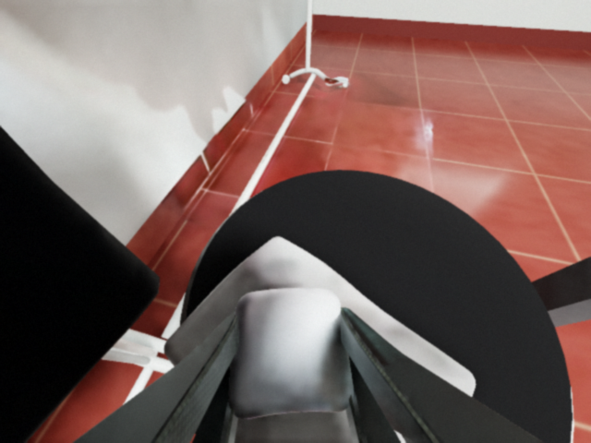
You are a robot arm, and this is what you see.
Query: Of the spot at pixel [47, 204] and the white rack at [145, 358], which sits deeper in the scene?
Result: the white rack at [145, 358]
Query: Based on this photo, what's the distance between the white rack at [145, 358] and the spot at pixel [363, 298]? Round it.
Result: 49 centimeters
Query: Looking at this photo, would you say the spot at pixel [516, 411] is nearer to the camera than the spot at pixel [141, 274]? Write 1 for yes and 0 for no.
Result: 1
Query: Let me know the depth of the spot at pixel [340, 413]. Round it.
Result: 10 centimeters
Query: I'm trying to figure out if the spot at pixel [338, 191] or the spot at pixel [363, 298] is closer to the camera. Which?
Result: the spot at pixel [363, 298]
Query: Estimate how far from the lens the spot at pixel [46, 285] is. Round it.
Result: 11 centimeters
